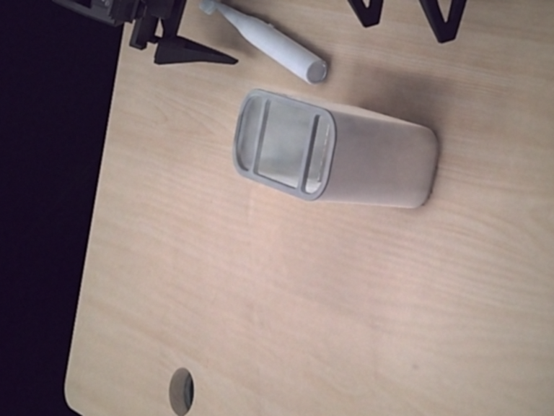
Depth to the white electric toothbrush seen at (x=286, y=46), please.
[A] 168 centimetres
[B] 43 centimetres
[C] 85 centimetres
A
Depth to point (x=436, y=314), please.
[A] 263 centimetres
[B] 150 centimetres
B
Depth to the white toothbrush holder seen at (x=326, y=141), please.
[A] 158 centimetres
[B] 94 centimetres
A
